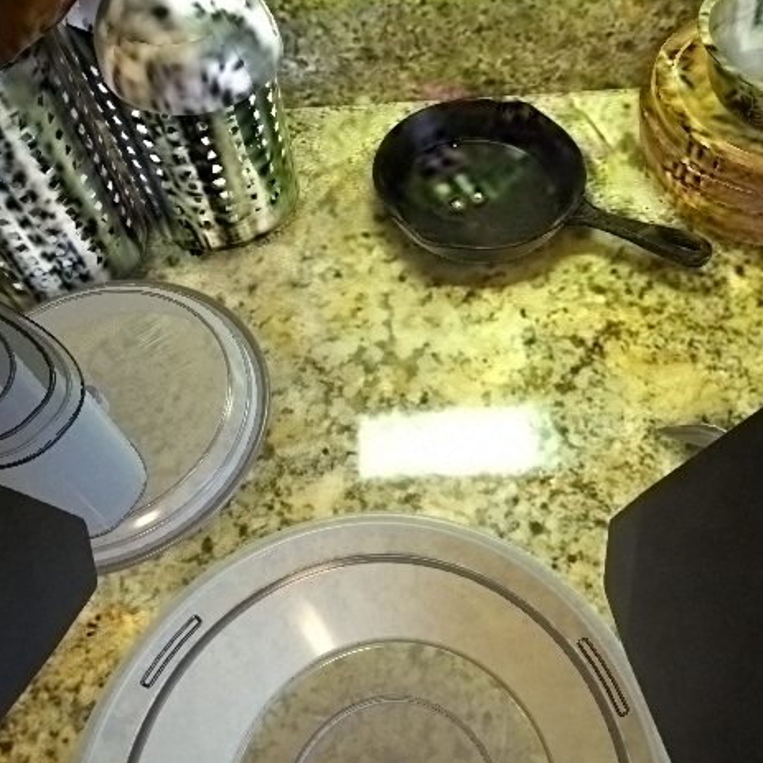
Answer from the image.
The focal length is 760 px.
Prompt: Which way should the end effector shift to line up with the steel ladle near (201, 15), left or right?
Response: left

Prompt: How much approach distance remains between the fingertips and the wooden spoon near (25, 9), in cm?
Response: roughly 32.9 cm

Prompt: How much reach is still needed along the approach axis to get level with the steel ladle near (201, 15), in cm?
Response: roughly 27.4 cm

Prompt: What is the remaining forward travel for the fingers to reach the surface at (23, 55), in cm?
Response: roughly 34.5 cm

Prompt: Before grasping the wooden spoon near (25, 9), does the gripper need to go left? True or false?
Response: true

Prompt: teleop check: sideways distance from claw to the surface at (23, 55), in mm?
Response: left by 207 mm

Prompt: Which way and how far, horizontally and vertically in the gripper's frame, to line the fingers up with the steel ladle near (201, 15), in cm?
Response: left by 9.0 cm, up by 9.0 cm

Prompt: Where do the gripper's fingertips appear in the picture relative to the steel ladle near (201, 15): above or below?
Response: below

